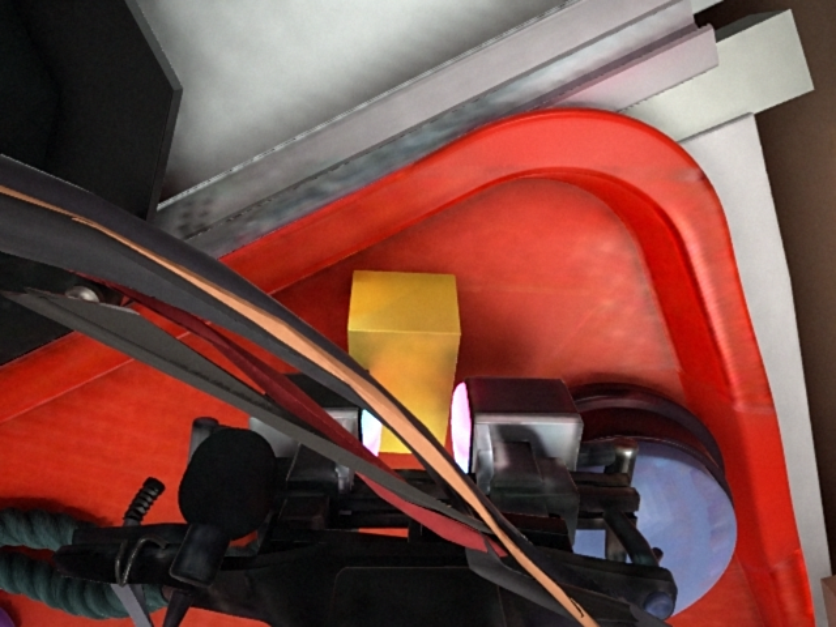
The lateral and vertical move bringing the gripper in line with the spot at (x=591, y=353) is 5.7 cm to the right and 0.6 cm up.
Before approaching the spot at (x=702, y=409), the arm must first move 9.6 cm to the right and 1.3 cm down.
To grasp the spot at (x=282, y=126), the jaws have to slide left.
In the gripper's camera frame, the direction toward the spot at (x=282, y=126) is up.
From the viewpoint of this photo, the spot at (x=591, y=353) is 18.9 cm away.
